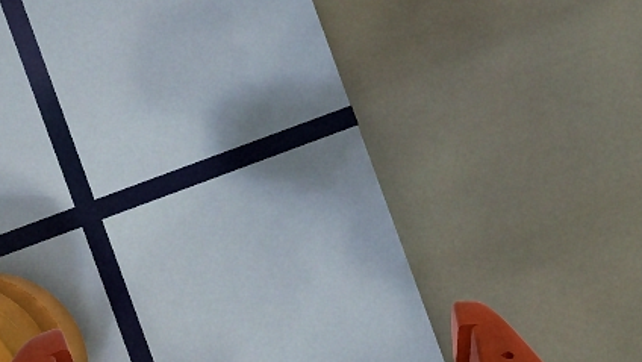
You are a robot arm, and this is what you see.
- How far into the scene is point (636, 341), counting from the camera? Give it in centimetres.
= 16.7
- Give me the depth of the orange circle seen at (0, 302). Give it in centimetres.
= 15.9
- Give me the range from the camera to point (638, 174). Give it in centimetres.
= 16.9
